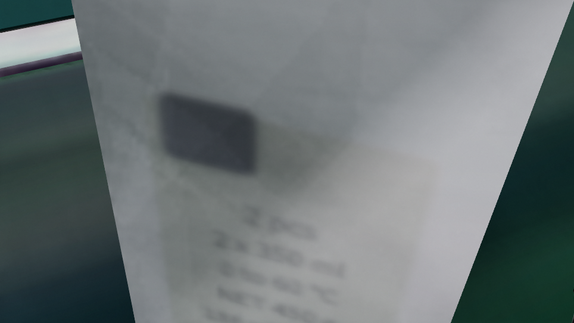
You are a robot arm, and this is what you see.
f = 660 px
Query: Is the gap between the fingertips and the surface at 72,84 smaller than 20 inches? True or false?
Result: true
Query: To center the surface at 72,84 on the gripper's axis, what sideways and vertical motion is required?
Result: left by 4.6 inches, down by 3.3 inches
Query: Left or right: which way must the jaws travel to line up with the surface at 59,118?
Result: left
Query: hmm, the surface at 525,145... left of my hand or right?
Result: right
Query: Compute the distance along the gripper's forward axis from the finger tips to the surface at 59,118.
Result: 10.1 inches
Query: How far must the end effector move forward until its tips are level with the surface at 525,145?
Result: 9.2 inches
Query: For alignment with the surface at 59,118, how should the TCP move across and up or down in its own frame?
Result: left by 4.6 inches, down by 3.6 inches
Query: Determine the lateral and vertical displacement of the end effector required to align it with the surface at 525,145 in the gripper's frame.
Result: right by 5.2 inches, down by 3.9 inches
